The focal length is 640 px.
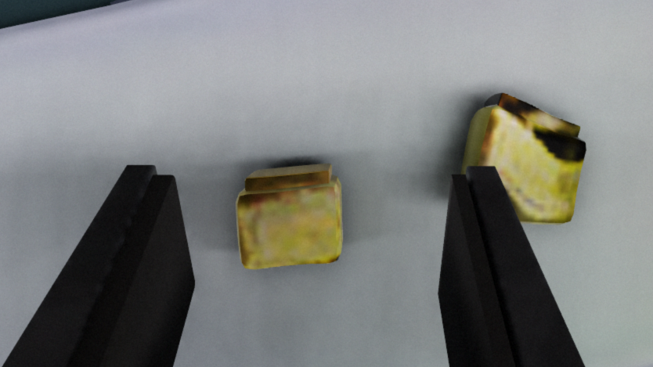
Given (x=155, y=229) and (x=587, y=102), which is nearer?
(x=155, y=229)

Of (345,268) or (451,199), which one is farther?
(345,268)

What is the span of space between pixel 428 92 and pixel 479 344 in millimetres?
99

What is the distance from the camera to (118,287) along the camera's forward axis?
7.5 centimetres

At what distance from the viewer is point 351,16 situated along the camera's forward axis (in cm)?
15.8

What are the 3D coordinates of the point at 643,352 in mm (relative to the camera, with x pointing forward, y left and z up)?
(171, -86, -46)

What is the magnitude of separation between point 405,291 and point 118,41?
9.7cm

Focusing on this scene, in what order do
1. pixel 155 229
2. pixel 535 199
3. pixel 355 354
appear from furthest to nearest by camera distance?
pixel 355 354
pixel 535 199
pixel 155 229

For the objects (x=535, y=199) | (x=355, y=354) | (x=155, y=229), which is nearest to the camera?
(x=155, y=229)

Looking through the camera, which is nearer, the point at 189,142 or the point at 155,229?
the point at 155,229

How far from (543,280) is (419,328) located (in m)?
0.100

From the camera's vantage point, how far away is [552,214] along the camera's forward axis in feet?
0.492

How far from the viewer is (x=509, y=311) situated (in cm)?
6.9

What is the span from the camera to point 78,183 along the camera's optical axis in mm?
163

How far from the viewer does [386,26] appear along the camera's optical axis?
0.159 m

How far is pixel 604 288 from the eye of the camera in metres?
0.168

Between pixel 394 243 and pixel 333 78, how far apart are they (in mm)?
45

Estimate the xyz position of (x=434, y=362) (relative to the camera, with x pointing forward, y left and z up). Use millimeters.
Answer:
(170, -29, -48)

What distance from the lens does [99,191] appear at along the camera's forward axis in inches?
6.43

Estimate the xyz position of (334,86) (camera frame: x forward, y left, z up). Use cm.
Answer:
(16.0, -0.2, 2.5)

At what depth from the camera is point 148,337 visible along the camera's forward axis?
3.21 inches

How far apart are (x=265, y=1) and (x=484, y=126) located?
62 mm
